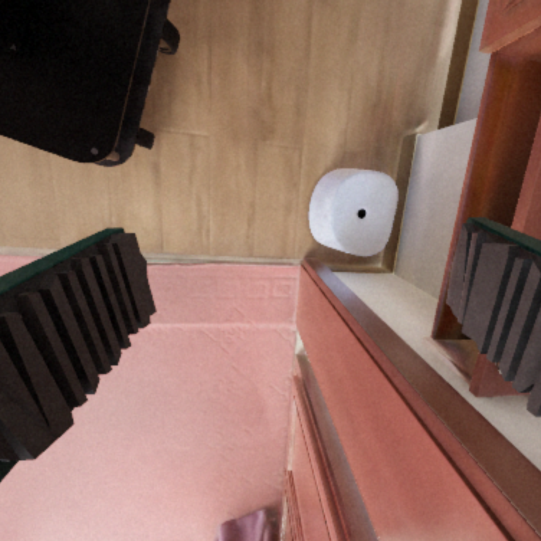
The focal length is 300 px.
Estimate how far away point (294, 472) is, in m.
1.150
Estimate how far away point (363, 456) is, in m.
0.537
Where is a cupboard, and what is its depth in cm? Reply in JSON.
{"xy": [310, 476], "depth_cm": 90.9}
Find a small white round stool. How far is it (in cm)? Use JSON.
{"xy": [338, 217], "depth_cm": 90.6}
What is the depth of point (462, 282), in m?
0.074
